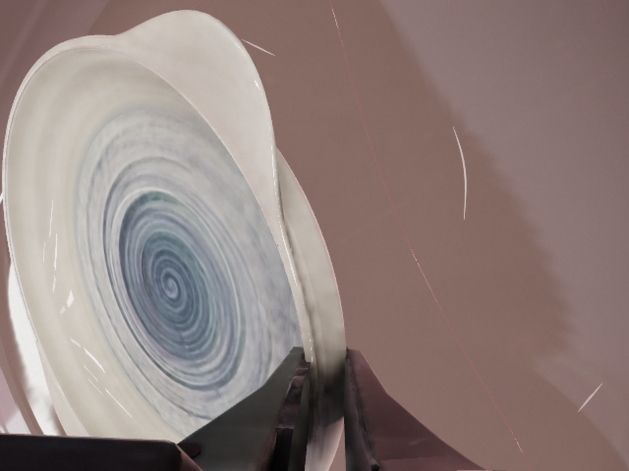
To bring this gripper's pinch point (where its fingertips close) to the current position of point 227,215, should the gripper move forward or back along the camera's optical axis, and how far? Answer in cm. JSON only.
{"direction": "forward", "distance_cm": 2.5}

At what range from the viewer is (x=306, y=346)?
12.4cm

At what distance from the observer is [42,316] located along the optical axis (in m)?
0.245

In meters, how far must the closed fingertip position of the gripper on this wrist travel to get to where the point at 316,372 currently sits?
0.015

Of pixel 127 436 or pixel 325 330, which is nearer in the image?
pixel 325 330

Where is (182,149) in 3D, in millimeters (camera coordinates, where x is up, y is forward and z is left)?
(30, 171, 46)

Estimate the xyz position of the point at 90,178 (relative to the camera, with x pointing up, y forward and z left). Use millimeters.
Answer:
(25, 215, 98)

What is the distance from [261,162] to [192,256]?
0.252 ft

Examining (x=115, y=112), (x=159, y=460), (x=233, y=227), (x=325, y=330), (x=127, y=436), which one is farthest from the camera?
(x=127, y=436)

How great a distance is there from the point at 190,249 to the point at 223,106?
0.075 meters

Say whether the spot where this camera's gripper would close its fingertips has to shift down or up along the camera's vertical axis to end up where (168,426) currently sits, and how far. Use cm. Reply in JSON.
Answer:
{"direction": "down", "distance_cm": 5.7}

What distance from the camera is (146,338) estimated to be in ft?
0.719

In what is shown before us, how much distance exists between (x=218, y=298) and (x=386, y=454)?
0.116m

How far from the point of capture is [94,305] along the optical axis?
0.243 m

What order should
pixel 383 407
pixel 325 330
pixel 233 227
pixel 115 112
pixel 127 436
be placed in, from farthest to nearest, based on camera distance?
pixel 127 436 > pixel 115 112 > pixel 233 227 > pixel 325 330 > pixel 383 407

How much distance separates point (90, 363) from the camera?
0.249 metres

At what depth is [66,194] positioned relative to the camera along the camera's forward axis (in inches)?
9.16

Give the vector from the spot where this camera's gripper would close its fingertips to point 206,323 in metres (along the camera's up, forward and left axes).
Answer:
(-0.003, 0.048, 0.044)

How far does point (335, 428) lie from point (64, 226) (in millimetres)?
175

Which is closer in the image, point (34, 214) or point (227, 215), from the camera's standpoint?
point (227, 215)

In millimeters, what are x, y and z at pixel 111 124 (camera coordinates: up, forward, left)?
(44, 195, 80)

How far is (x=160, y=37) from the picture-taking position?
5.13 inches

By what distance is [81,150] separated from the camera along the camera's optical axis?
0.705ft

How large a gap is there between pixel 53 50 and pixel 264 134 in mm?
98

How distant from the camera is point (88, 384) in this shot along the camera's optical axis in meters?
0.245

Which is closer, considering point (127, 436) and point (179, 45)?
point (179, 45)

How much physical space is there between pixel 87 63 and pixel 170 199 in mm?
55
